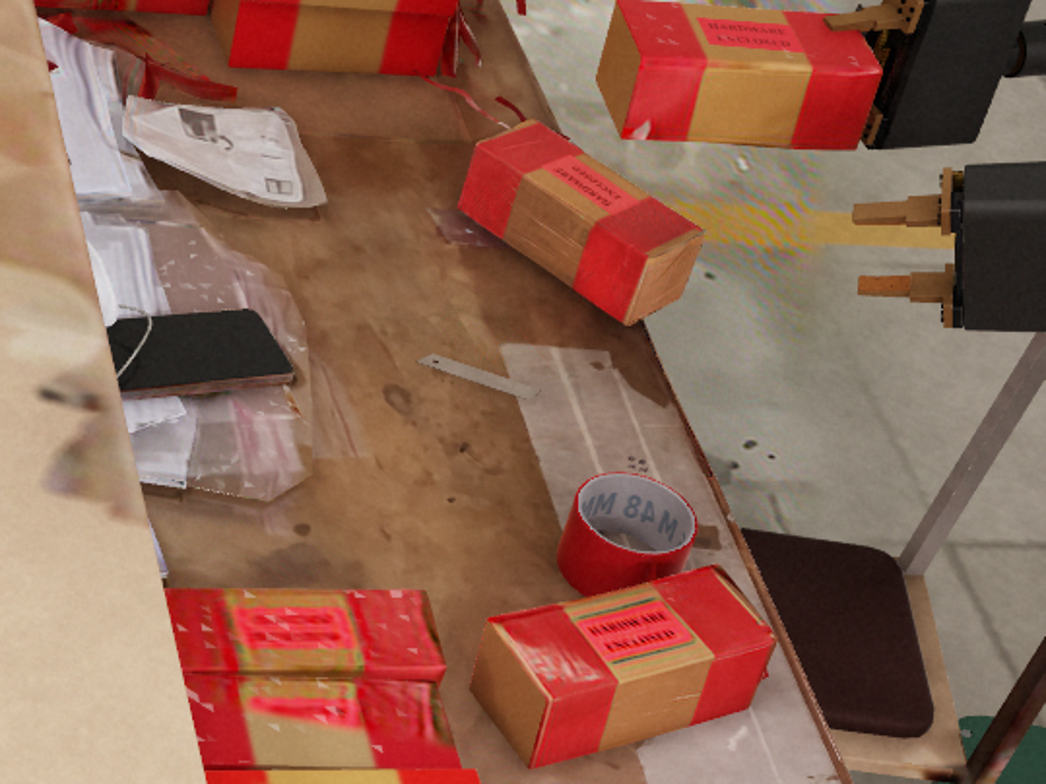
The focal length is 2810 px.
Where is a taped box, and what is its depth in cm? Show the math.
Position in the image: (719, 66)
Edges: (598, 67), (879, 84)
Size in the image = √((879 − 598)² + (84 − 67)²) = 282 px
Actual size ≈ 20.3 cm
Depth = focal length × actual size / size in the image = 2810 × 20.3 / 282 = 202.3 cm
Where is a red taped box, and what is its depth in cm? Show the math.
Position in the image: (649, 268)
Edges: (508, 244), (572, 145)
Size in the image = √((572 − 508)² + (244 − 145)²) = 118 px
Actual size ≈ 9.8 cm
Depth = focal length × actual size / size in the image = 2810 × 9.8 / 118 = 233.4 cm
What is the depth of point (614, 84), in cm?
204.0
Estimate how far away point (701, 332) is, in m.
3.63
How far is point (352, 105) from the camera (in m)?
2.41
